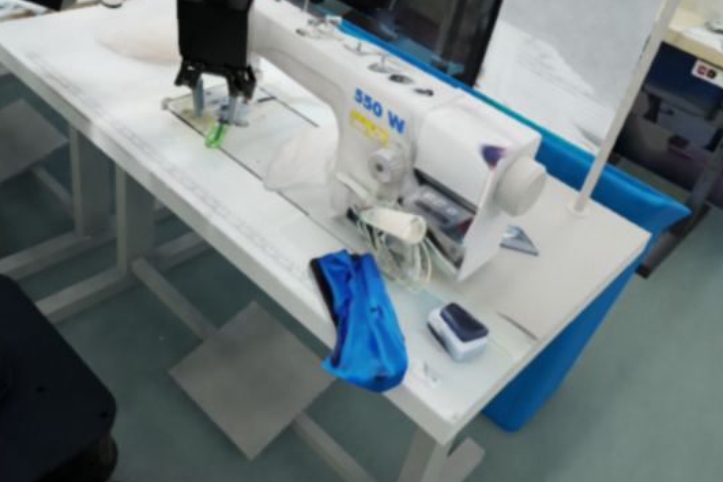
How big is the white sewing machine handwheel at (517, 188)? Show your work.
Real size ≈ 7.0 cm
Edge pixels: (503, 211), (536, 162)
Apparent size = √((536 − 503)² + (211 − 162)²) = 59 px
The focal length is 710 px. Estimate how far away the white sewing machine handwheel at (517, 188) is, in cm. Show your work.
Depth = focal length × real size ÷ apparent size = 710 × 7.0 ÷ 59 = 84.2 cm
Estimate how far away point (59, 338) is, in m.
1.325
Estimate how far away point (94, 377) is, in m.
1.269
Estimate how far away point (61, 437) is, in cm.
116.6
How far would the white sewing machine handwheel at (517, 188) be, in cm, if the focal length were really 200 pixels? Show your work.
Depth = focal length × real size ÷ apparent size = 200 × 7.0 ÷ 59 = 23.7 cm
